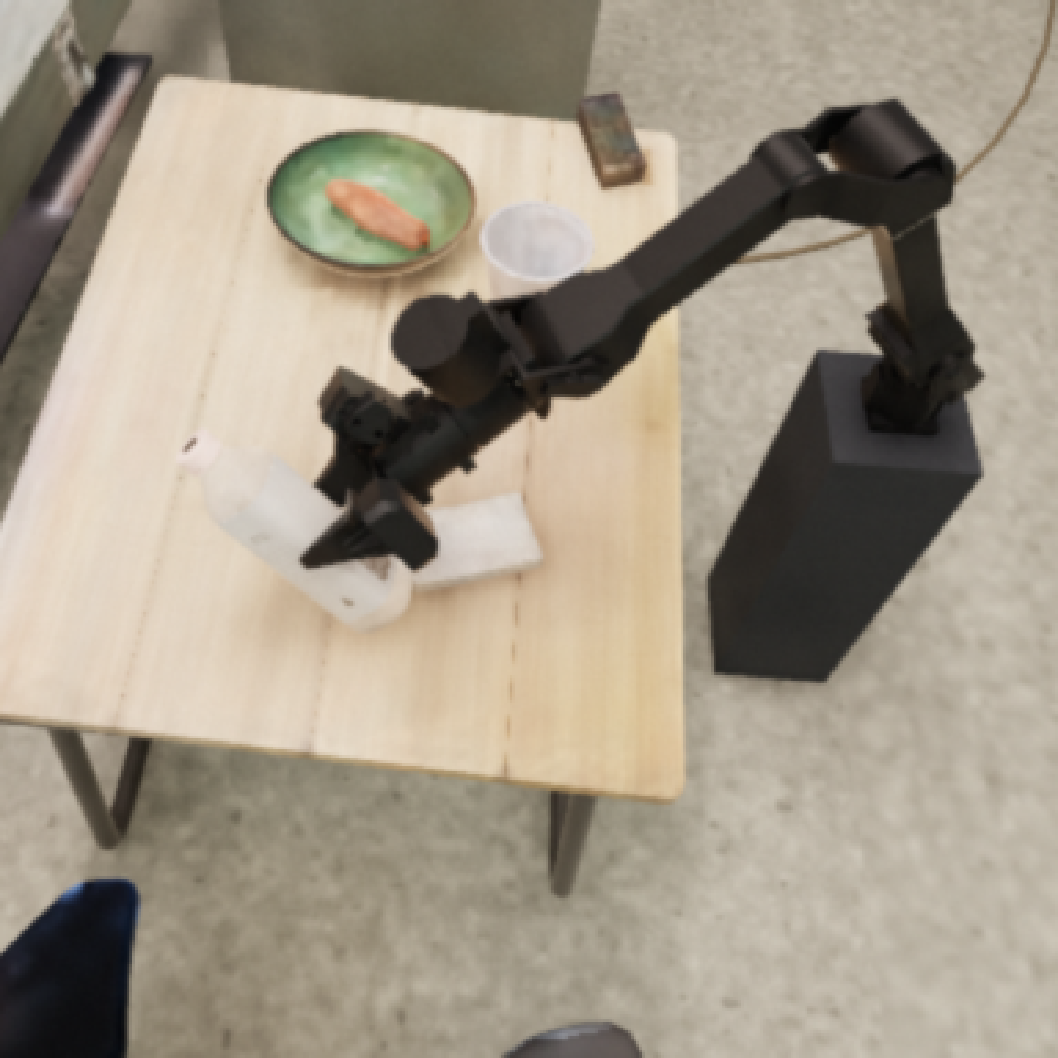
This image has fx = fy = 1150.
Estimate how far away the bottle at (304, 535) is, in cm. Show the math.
Real size: about 18.9 cm
Edge pixels: (212, 462), (402, 614)
Size in pixels = sqrt((402 - 212)^2 + (614 - 462)^2) = 243 px
Depth = focal length * real size / size in pixels = 1150 * 18.9 / 243 = 89.4 cm
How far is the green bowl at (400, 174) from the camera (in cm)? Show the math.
Real size: about 21.2 cm
Edge pixels: (267, 202), (476, 202)
Size in pixels = 476 - 267 = 209 px
Depth = focal length * real size / size in pixels = 1150 * 21.2 / 209 = 116.7 cm
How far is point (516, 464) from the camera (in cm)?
105.7
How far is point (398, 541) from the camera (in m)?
0.791
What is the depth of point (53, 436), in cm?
105.2
